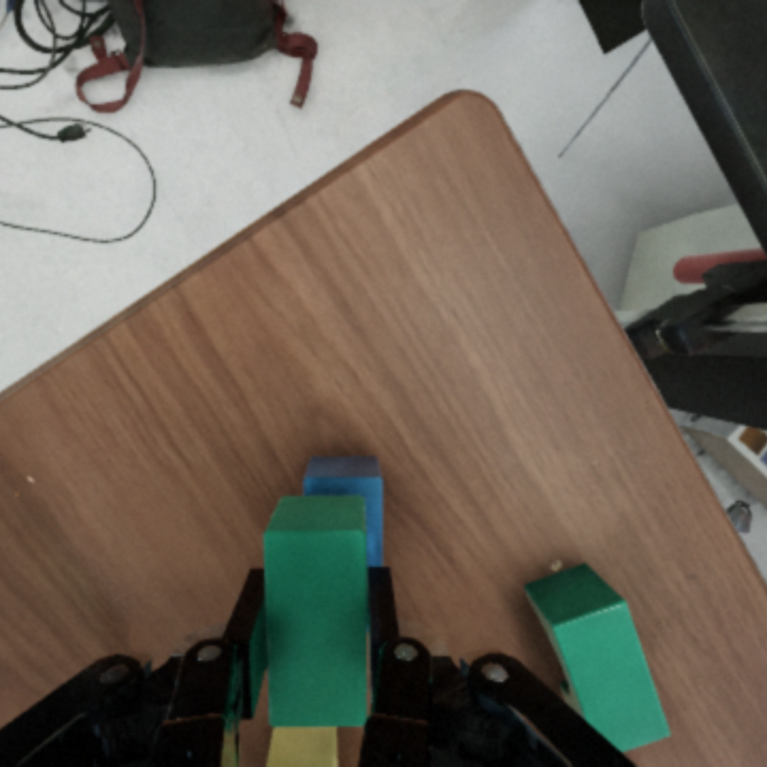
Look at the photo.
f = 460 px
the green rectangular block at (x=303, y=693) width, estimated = 1 inch.
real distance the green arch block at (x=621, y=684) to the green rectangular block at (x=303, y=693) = 5 inches.
